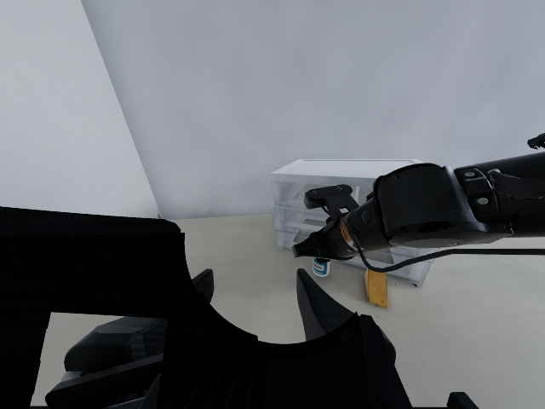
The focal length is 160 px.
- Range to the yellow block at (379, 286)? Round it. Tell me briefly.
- About 32 cm from the camera.
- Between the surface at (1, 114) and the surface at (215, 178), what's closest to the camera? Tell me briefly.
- The surface at (1, 114) sits closer.
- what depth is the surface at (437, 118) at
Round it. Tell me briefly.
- Approximately 58 cm.
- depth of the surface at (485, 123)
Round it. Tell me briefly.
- It's roughly 59 cm from the lens.
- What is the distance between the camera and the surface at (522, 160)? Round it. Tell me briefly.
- 10 cm, roughly.
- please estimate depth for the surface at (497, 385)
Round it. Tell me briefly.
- Approximately 21 cm.
